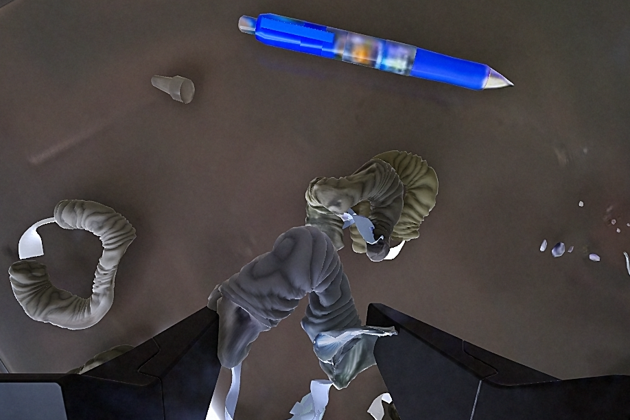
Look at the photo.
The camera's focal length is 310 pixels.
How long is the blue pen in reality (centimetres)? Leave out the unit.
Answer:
15.1
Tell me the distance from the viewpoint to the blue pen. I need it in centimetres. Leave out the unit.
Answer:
16.4
